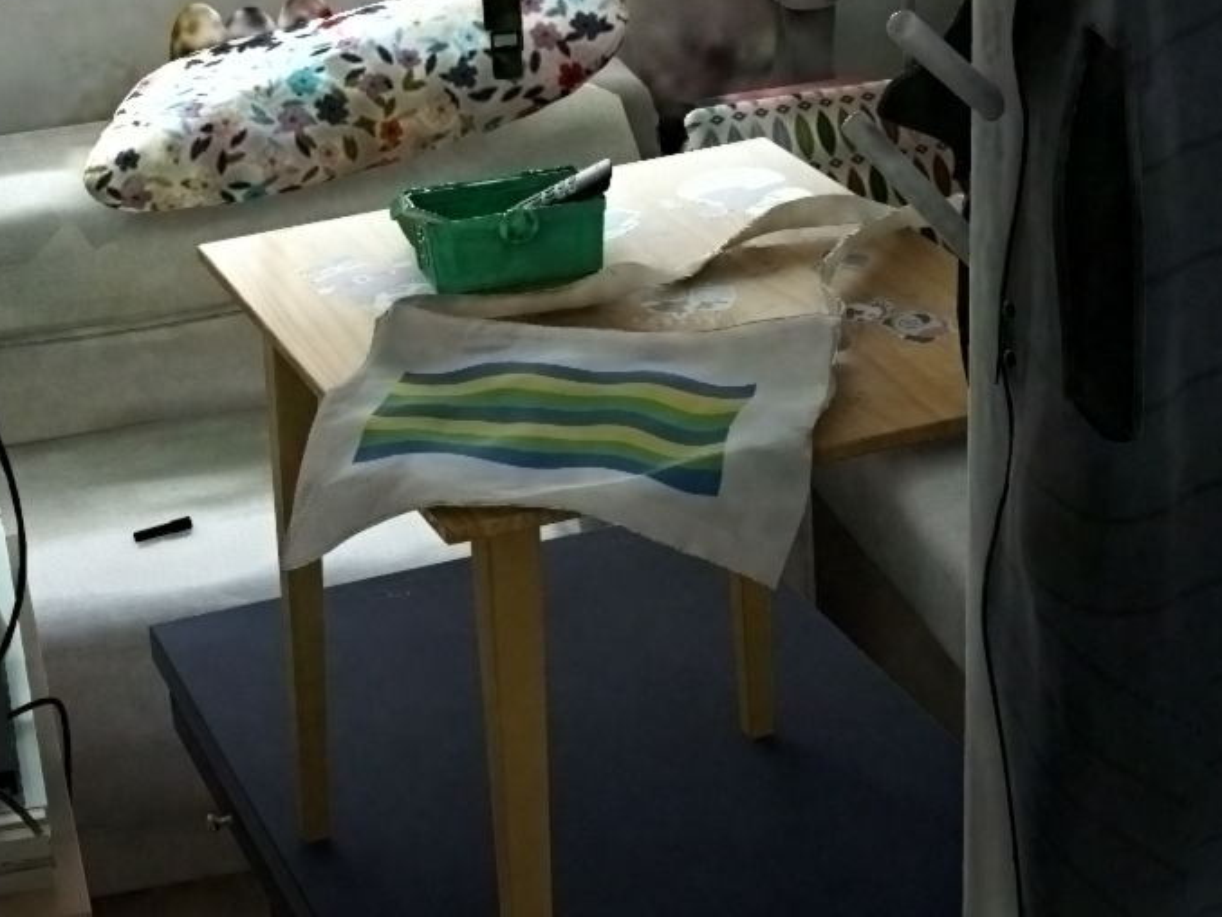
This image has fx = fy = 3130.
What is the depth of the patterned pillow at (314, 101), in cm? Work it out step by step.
Actual size ~ 67.7 cm
Opposite edges: (86, 162), (627, 19)
Size in pixels = sqrt((627 - 86)**2 + (162 - 19)**2) = 560 px
Depth = focal length * actual size / size in pixels = 3130 * 67.7 / 560 = 378.4 cm
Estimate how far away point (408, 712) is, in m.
2.83
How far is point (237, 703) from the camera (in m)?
2.88
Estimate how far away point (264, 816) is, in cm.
268.4
